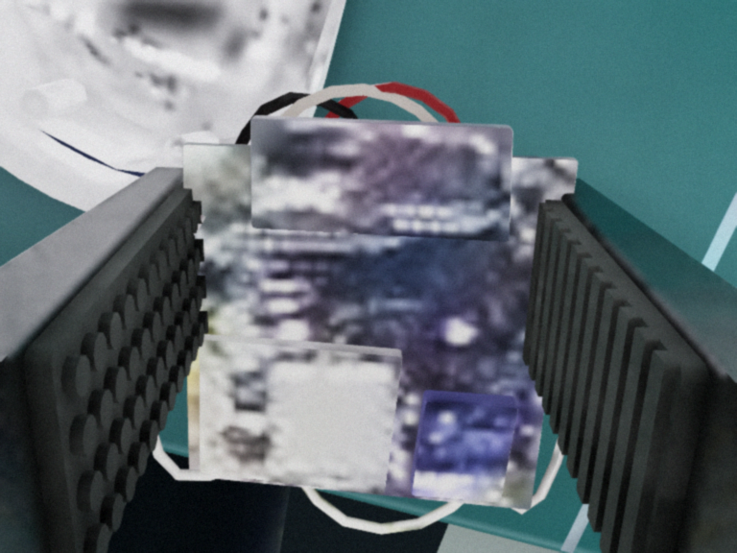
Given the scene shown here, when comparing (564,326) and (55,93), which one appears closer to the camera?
(564,326)

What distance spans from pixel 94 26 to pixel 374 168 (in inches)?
3.56

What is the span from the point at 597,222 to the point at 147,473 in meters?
0.408

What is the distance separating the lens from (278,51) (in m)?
0.157

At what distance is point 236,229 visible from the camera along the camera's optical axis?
100 millimetres

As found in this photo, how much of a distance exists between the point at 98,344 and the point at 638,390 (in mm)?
43

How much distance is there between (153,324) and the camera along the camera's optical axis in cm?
7.7

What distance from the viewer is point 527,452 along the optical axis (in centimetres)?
11.0

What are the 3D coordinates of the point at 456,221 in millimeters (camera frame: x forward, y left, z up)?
(96, -11, 7)

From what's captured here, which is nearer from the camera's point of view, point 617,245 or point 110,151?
point 617,245

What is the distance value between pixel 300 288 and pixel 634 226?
1.69 inches

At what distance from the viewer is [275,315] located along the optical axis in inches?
4.10

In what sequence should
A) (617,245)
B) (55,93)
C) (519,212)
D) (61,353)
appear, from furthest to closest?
(55,93)
(519,212)
(617,245)
(61,353)

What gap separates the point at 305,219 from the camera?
9.7cm

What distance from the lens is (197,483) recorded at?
0.449 m

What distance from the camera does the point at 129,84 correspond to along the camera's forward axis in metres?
0.159

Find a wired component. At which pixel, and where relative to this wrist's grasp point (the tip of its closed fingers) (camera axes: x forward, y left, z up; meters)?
[431,285], offset (-0.006, -0.009, -0.004)

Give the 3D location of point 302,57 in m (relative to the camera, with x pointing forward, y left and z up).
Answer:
(0.157, 0.013, 0.045)
